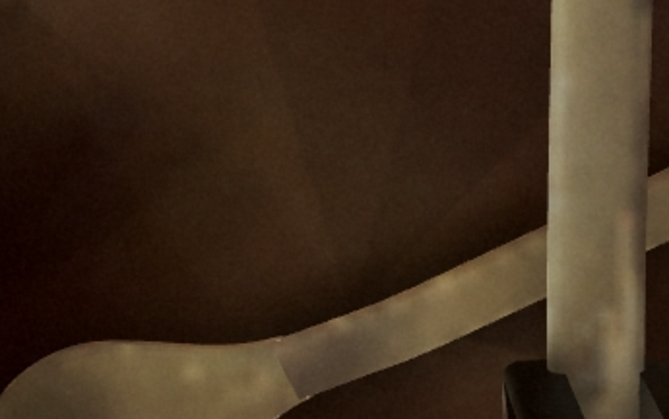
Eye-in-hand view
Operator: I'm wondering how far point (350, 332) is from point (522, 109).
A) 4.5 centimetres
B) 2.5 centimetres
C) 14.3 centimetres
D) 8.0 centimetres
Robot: A) 4.5 centimetres
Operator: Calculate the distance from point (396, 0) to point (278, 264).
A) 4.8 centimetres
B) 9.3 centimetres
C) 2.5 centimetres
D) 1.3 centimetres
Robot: A) 4.8 centimetres
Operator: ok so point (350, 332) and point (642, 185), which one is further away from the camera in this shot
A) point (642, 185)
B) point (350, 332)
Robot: B) point (350, 332)
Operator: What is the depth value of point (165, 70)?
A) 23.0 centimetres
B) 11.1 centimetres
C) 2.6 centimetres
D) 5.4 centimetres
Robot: A) 23.0 centimetres
